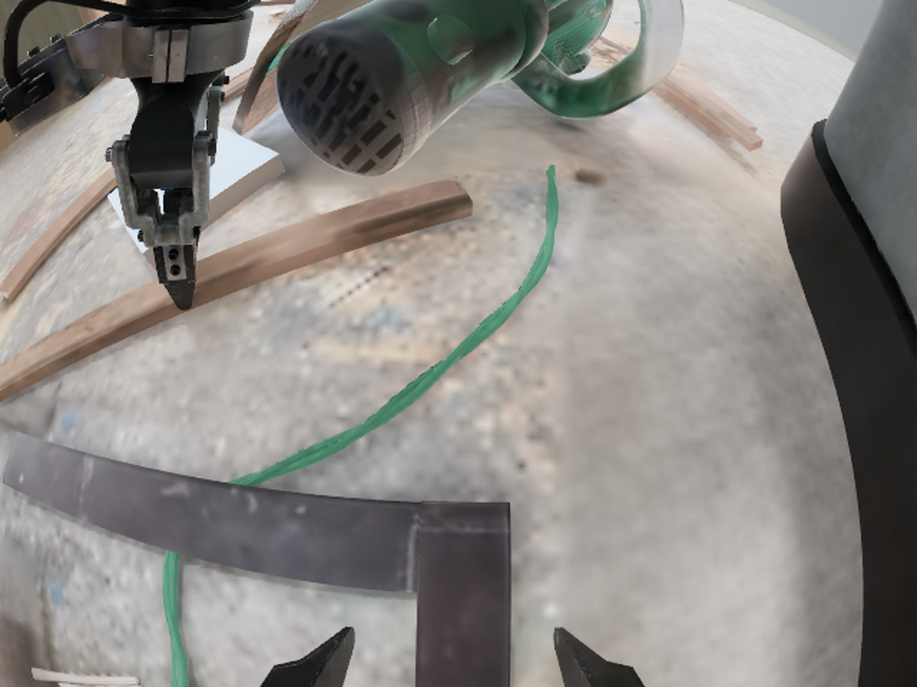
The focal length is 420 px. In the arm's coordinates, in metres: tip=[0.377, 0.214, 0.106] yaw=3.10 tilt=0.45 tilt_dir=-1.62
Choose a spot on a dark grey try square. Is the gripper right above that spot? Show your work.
Dark grey try square: pixel (420, 550)
Spot straight below the gripper: (454, 625)
Gap right in the image ≈ -0.013 m
Gap up in the image ≈ 0.028 m
Image right, in the arm's axes = (cos(yaw), sin(yaw)) = (cos(3.10), sin(3.10)) = (-0.999, 0.042)
Image up, in the arm's axes = (-sin(yaw), cos(yaw)) = (-0.042, -0.999)
Move = gap right × image right + gap up × image up = -0.013 × (-0.999, 0.042) + 0.028 × (-0.042, -0.999) = (0.012, -0.029) m
Target = tip + move = (0.377, 0.214) + (0.012, -0.029) = (0.389, 0.185) m
Length of the move = √(0.012² + (-0.029)²) = 0.031 m
Lined up (within 0.02 m)? 0.031 ≥ 0.02, so no
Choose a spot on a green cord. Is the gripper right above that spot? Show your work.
Green cord: pixel (467, 344)
Spot straight below the gripper: (454, 625)
Gap right in the image ≈ 0.006 m
Gap up in the image ≈ 0.120 m
Image right, in the arm's axes = (cos(yaw), sin(yaw)) = (cos(3.10), sin(3.10)) = (-0.999, 0.042)
Image up, in the arm's axes = (-sin(yaw), cos(yaw)) = (-0.042, -0.999)
Move = gap right × image right + gap up × image up = 0.006 × (-0.999, 0.042) + 0.120 × (-0.042, -0.999) = (-0.011, -0.120) m
Target = tip + move = (0.377, 0.214) + (-0.011, -0.120) = (0.366, 0.094) m
Length of the move = √((-0.011)² + (-0.120)²) = 0.121 m
Lined up (within 0.02 m)? 0.121 ≥ 0.02, so no
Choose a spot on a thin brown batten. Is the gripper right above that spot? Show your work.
Thin brown batten: pixel (115, 319)
Spot straight below the gripper: (454, 625)
Gap right in the image ≈ -0.205 m
Gap up in the image ≈ 0.134 m
Image right, in the arm's axes = (cos(yaw), sin(yaw)) = (cos(3.10), sin(3.10)) = (-0.999, 0.042)
Image up, in the arm's axes = (-sin(yaw), cos(yaw)) = (-0.042, -0.999)
Move = gap right × image right + gap up × image up = -0.205 × (-0.999, 0.042) + 0.134 × (-0.042, -0.999) = (0.199, -0.142) m
Target = tip + move = (0.377, 0.214) + (0.199, -0.142) = (0.576, 0.072) m
Length of the move = √(0.199² + (-0.142)²) = 0.244 m
Lined up (within 0.02 m)? 0.244 ≥ 0.02, so no
